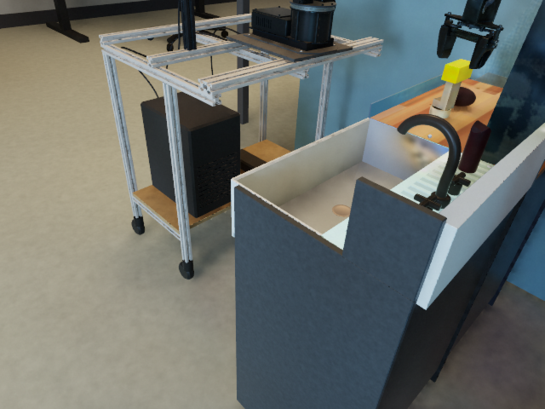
Prompt: From the camera's point of view, which is nearer: the dark red cylinder seen at column 470, row 156 or the yellow block seen at column 460, row 73?
Response: dark red cylinder

Prompt: Give me the range from the camera to the beige block seen at column 451, row 89. Answer in cm. Just the number.
Response: 75.2

Prompt: Which is farther out, the spot at column 428, row 229 or the spot at column 521, row 366?
Response: spot at column 521, row 366

Prompt: Range to the spot at column 527, row 187 (cm)? Just the number.
Response: 58.4

Prompt: Depth to the spot at column 306, row 333, please. Answer in cm. Just the number.
Response: 56.9

Prompt: Roughly how far is the beige block seen at column 451, row 89 from the spot at column 134, row 288 in the actual scene (cm)? Just the number.
Response: 90.5

Prompt: Depth estimate for the spot at column 507, row 308, please. Answer in cm. Just the number.
Response: 111.0

Prompt: Straight-line distance, the spot at column 428, row 229 to the spot at column 527, row 187 (cm)? Just the number.
Response: 32.4

